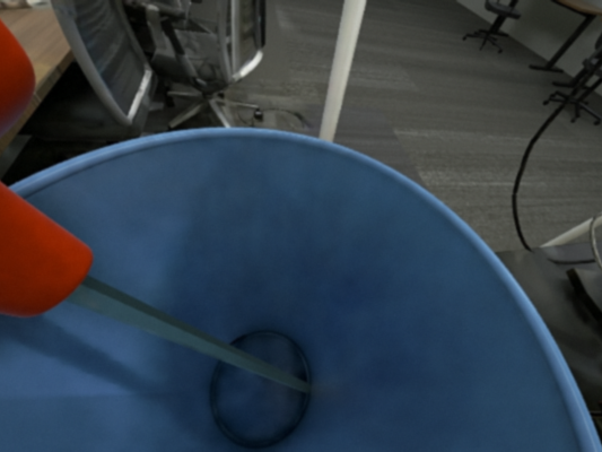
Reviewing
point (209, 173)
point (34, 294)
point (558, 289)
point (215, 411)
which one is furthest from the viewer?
point (558, 289)

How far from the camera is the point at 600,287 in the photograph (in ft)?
0.98

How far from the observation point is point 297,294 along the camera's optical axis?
0.11 m

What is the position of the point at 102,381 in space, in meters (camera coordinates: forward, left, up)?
(0.062, 0.048, -0.038)

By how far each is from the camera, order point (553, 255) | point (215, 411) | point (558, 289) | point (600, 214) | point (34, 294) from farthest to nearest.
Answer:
point (553, 255) → point (558, 289) → point (600, 214) → point (215, 411) → point (34, 294)

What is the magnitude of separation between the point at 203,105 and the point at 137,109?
74.7 centimetres

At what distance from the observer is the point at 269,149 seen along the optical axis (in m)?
0.06

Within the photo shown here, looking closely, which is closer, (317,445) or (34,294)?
(34,294)

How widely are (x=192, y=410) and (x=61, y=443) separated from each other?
0.224ft

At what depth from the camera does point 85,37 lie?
0.72 metres

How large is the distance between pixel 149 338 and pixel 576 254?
539 mm

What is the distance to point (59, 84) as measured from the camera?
1.02 m

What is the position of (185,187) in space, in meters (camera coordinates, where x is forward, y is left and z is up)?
(0.061, 0.028, 0.009)

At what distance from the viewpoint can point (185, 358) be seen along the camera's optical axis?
104 mm

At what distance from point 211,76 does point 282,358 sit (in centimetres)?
159.9

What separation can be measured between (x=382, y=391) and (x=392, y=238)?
0.05m

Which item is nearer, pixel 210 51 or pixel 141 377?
pixel 141 377

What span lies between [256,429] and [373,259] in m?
0.12

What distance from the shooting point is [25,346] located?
0.04 m

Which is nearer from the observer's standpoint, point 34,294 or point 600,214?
point 34,294

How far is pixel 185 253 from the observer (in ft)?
0.25

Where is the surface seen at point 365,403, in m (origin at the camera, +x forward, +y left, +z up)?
(0.081, -0.021, -0.058)

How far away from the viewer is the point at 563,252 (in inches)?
14.09
